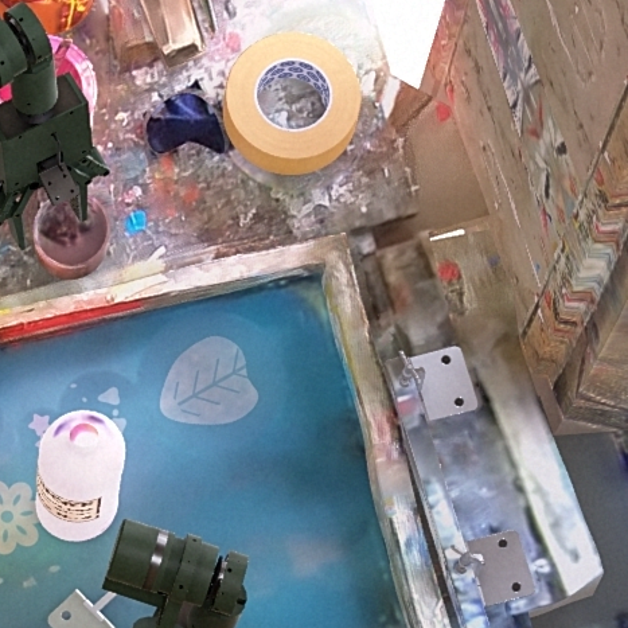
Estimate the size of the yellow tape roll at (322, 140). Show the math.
Actual span ≈ 14.6 cm
Edge pixels: (292, 32), (292, 174)
Span in the image = 174 − 32 = 142 px
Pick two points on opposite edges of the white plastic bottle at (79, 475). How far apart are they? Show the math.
Actual span ≈ 8.0 cm
Edge pixels: (37, 470), (119, 480)
Span in the image = √((119 − 37)² + (480 − 470)²) = 83 px
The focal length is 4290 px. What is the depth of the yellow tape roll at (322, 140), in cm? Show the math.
Distance = focal length × actual span ÷ span in the image = 4290 × 14.6 ÷ 142 = 441.1 cm
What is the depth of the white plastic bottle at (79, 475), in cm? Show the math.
Distance = focal length × actual span ÷ span in the image = 4290 × 8.0 ÷ 83 = 413.5 cm
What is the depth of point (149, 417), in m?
4.350
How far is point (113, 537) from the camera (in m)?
4.317
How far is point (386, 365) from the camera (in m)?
4.323
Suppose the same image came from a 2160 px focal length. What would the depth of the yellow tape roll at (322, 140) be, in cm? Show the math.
Distance = focal length × actual span ÷ span in the image = 2160 × 14.6 ÷ 142 = 222.1 cm
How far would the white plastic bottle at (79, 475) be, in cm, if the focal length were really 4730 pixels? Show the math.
Distance = focal length × actual span ÷ span in the image = 4730 × 8.0 ÷ 83 = 455.9 cm
